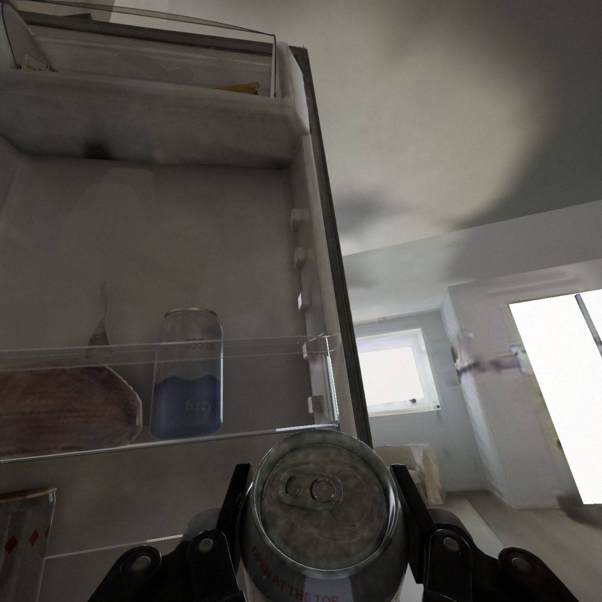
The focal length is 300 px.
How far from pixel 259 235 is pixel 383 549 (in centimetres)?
39.4

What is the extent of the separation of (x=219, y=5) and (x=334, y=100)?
67.7 centimetres

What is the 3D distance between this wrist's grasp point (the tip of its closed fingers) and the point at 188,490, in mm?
241

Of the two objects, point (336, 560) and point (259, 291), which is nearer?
point (336, 560)

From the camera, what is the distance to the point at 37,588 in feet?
0.802

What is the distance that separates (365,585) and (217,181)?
0.481 m

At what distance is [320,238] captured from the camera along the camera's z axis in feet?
1.173

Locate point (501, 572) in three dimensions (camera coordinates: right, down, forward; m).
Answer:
(0.061, 0.083, 0.092)

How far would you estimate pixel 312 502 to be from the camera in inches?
4.36

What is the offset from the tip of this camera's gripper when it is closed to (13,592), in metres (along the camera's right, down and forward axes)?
(-0.224, 0.134, 0.077)

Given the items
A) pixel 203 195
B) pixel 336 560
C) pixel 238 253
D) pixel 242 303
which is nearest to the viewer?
pixel 336 560

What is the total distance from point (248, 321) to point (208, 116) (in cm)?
26.3

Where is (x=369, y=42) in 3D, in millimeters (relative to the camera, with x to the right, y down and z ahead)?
(324, -1224, 1431)

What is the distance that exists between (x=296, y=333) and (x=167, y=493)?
0.724 feet

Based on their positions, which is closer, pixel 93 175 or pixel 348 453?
pixel 348 453

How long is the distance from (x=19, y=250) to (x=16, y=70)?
7.82 inches

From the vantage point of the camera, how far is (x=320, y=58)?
147.5 cm

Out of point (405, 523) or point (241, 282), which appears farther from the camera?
point (241, 282)

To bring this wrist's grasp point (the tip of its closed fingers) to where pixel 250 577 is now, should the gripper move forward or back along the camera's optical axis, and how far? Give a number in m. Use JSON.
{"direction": "back", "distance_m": 0.048}

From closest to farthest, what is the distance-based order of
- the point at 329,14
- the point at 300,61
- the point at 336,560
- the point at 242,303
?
the point at 336,560, the point at 242,303, the point at 300,61, the point at 329,14

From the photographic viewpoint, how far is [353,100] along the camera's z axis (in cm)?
168.6

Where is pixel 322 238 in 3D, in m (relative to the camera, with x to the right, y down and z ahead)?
(0.025, -0.074, 0.358)

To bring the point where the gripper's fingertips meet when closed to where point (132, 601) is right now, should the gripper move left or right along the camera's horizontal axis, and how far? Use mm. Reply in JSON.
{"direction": "left", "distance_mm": 54}

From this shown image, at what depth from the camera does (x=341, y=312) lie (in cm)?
36.7

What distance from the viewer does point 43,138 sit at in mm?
399

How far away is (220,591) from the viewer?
8.3 cm

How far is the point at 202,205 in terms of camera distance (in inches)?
17.38
